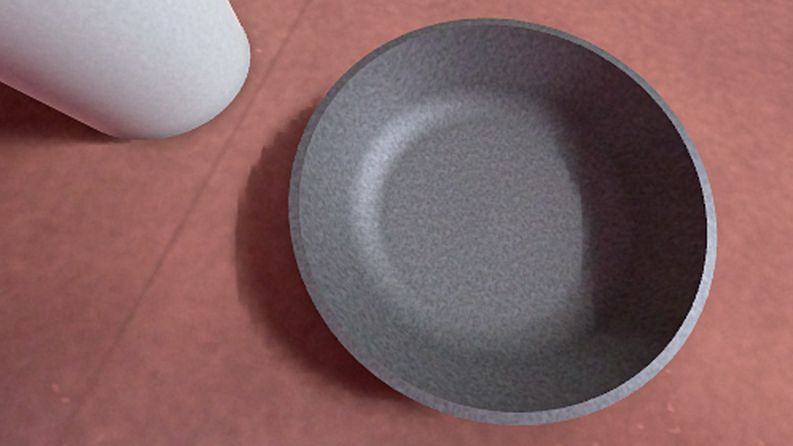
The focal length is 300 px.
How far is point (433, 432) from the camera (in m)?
0.232
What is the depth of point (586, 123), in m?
0.280
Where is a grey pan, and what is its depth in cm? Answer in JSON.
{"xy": [502, 242], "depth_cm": 26.7}
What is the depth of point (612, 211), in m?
0.270
